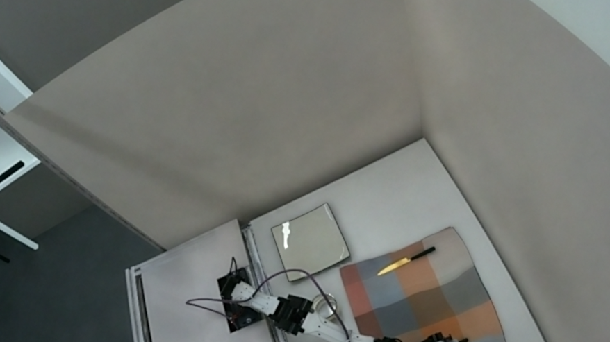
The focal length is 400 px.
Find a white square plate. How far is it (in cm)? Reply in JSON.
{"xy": [313, 250], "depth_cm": 129.7}
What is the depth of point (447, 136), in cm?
113.9
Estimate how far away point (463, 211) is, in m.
1.188
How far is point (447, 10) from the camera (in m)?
0.748
